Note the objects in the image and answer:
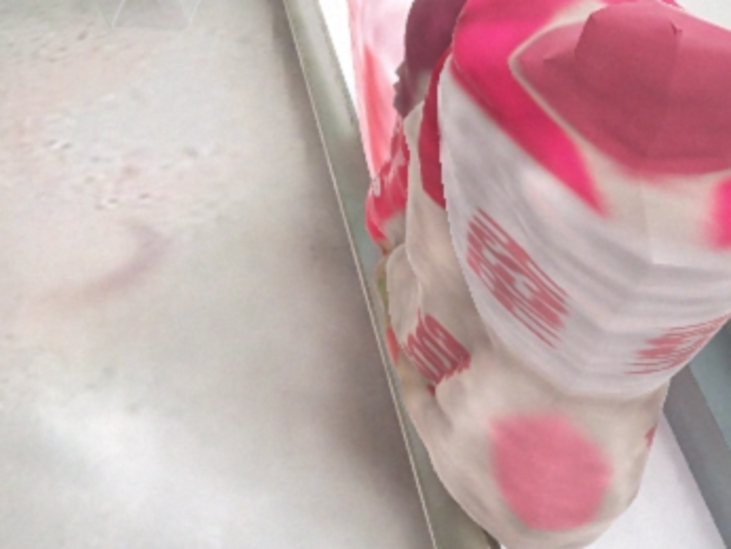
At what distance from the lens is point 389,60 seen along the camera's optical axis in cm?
36.8

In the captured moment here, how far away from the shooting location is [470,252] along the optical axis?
0.274 m

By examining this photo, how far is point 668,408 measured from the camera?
403mm

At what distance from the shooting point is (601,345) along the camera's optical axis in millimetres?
255

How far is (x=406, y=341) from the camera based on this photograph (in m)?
0.360

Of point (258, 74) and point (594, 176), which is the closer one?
point (594, 176)

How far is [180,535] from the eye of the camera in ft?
1.509

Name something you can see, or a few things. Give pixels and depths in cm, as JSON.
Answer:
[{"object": "red snack bag", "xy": [514, 191], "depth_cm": 22.8}]

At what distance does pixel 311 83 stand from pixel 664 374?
1.102 feet

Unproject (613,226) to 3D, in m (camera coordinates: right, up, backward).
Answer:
(0.059, 0.011, -0.208)

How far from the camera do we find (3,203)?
1.943 feet

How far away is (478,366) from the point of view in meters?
0.321

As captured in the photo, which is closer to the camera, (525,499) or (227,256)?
(525,499)

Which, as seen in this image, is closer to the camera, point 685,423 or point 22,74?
point 685,423

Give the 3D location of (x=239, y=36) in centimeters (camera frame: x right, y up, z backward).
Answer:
(-9.2, 17.6, -65.4)

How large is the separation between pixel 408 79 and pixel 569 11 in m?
0.093

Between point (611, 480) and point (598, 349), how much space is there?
0.095 m

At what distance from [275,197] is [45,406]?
0.185 m
